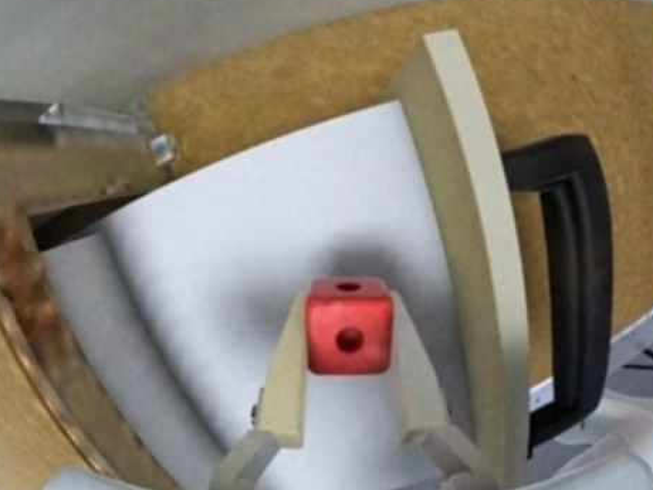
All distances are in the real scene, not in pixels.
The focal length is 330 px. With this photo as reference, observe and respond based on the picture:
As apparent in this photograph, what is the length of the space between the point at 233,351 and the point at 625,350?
94.6cm

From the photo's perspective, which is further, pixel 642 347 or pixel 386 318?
pixel 642 347

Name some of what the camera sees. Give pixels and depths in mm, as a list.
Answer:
- red cube (334, 330): 124 mm

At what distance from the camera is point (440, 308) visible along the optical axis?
8.05 inches

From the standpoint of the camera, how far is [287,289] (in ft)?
0.661

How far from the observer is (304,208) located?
0.626 feet

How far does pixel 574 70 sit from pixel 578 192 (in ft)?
0.833

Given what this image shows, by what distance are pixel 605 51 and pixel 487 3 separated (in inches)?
6.95

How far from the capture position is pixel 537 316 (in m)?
0.323

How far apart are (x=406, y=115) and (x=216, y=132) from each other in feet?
0.601

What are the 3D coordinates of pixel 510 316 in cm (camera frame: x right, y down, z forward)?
(8.4, 3.2, 13.1)

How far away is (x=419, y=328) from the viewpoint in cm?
20.7

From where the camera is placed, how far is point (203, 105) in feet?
0.897

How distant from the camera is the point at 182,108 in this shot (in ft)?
0.897

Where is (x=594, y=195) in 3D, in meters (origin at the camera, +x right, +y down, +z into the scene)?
(0.144, -0.028, 0.134)

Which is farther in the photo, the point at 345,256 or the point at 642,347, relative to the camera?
the point at 642,347

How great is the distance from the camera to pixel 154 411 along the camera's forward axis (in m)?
0.183

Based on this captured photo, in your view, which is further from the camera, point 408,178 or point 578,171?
point 408,178
